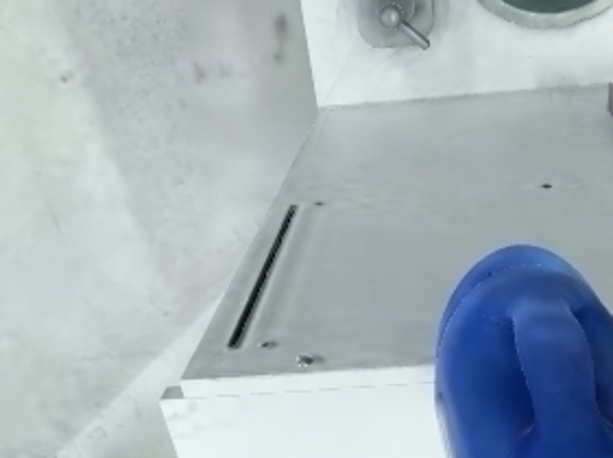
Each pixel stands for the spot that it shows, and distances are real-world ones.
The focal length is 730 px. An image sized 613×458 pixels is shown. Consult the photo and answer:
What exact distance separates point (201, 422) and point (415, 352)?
0.089 meters

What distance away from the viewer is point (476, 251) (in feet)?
1.112

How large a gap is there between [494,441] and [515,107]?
17.83 inches

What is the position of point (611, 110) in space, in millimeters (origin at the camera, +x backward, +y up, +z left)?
(-502, 83, -212)

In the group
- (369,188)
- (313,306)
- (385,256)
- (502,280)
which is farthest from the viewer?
(369,188)

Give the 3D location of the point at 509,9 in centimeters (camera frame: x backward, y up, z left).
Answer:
(-56.5, 16.3, -15.4)

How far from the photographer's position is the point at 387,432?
0.912 feet

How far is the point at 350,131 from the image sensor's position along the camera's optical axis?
1.820 ft

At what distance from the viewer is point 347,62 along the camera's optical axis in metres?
0.605

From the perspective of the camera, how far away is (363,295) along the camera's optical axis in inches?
12.48

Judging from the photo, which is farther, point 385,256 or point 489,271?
point 385,256

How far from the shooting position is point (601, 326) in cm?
15.7

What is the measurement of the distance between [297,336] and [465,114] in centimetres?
31.7

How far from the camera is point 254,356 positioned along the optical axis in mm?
285

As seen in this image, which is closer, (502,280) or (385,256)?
(502,280)

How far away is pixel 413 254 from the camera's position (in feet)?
1.140

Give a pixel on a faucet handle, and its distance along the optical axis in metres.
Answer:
(400, 1), 0.536 metres

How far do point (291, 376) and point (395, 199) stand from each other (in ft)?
0.562
